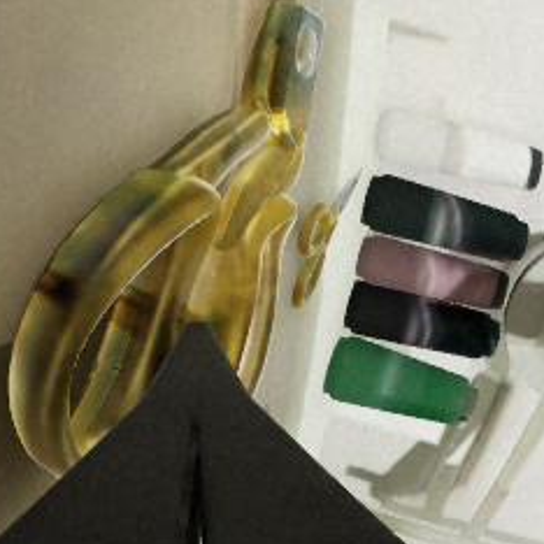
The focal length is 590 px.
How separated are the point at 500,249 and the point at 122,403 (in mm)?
329

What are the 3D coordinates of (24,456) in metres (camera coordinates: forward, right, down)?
(0.100, -0.045, 0.036)

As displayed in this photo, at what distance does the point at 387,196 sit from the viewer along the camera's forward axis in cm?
39.3

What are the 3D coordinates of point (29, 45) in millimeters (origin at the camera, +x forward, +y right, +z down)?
(73, -34, -32)

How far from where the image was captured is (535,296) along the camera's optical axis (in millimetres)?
392

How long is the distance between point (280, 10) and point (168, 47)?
0.052 m

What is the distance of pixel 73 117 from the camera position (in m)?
0.088

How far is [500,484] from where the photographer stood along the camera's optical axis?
497 millimetres

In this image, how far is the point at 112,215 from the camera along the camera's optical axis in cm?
9.6

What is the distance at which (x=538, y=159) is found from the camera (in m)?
0.354

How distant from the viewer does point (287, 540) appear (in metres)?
0.052

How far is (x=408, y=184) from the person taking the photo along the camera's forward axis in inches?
15.62
